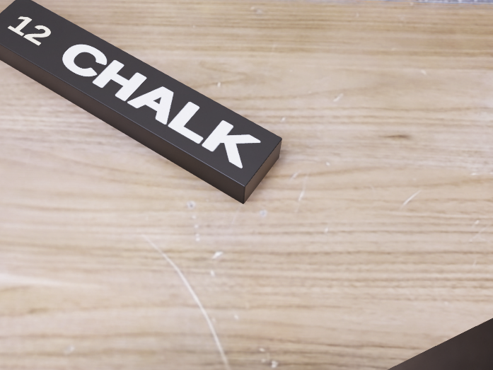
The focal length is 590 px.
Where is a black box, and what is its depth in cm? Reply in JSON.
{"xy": [231, 141], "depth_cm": 36.6}
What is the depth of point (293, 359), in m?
0.329
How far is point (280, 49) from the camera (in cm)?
42.7
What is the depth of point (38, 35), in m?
0.403
